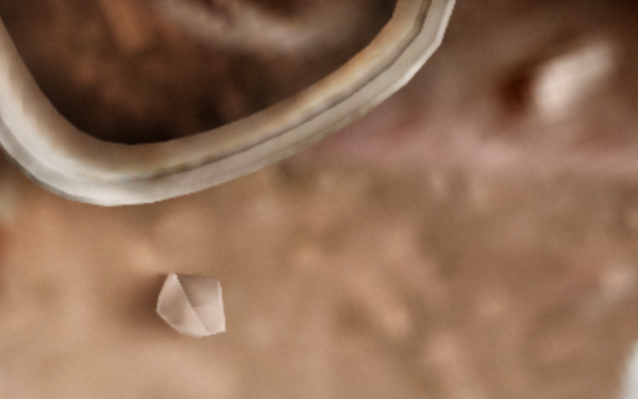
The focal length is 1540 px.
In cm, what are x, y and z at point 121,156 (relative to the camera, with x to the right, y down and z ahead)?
(-1.8, -0.4, 13.6)

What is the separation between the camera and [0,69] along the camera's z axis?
13.1 cm

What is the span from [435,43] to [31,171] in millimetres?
34

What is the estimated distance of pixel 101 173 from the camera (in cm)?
12.6

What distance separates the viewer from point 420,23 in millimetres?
121

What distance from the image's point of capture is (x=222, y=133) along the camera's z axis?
136 millimetres

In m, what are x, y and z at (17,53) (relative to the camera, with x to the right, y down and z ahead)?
(-0.028, -0.014, 0.141)

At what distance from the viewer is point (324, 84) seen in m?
0.136

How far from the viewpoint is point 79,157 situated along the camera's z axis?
0.131 m

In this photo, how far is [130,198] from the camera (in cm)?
12.5

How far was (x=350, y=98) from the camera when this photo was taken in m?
0.122

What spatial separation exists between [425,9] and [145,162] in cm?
2.8

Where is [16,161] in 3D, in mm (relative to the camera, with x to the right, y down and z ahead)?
(-25, -3, 125)

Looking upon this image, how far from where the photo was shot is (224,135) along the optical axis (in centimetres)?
13.5
